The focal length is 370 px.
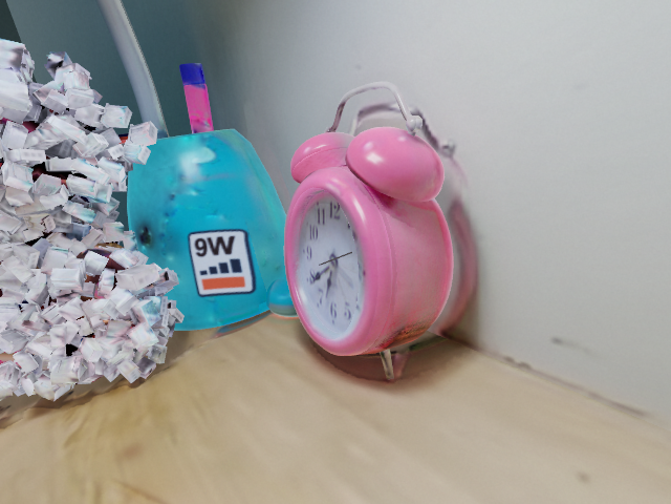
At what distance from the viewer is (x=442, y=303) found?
0.508 ft

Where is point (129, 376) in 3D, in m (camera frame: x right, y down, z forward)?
(-0.098, 0.059, 0.177)

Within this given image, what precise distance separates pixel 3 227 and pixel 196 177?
0.294ft

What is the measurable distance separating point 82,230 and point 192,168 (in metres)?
0.07

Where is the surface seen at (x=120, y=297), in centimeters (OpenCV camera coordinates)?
(-10.3, 2.2, 17.8)

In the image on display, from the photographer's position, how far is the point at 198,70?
215 mm

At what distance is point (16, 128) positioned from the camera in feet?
0.49

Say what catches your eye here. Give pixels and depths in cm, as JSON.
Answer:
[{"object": "pink alarm clock", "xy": [363, 270], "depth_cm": 13.6}]

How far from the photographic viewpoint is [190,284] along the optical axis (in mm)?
222

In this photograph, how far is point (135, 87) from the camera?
0.25 m

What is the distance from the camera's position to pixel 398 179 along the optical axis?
0.422 ft

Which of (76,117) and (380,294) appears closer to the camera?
(380,294)

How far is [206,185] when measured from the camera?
217 millimetres

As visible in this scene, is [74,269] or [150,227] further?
[150,227]

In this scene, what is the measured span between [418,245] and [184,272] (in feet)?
0.48

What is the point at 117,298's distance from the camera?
17.7 centimetres

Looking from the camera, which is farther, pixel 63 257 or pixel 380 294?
pixel 63 257
